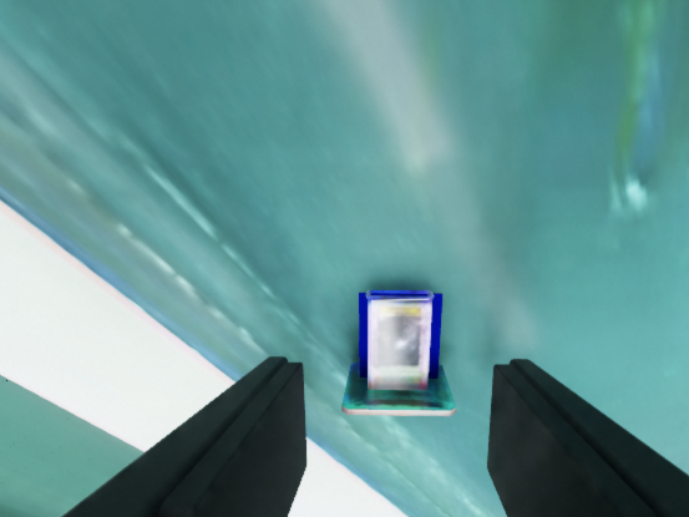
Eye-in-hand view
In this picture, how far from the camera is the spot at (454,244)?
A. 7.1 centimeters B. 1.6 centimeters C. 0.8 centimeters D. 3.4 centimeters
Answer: A. 7.1 centimeters
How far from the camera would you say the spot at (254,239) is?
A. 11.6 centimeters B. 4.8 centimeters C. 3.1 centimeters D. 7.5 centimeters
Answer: D. 7.5 centimeters
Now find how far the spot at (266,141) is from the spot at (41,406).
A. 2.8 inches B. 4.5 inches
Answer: B. 4.5 inches
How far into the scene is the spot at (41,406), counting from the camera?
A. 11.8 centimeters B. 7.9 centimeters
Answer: A. 11.8 centimeters
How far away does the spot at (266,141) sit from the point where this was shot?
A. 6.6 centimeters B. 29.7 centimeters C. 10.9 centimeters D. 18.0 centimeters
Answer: A. 6.6 centimeters
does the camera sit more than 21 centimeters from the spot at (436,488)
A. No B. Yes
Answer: A. No
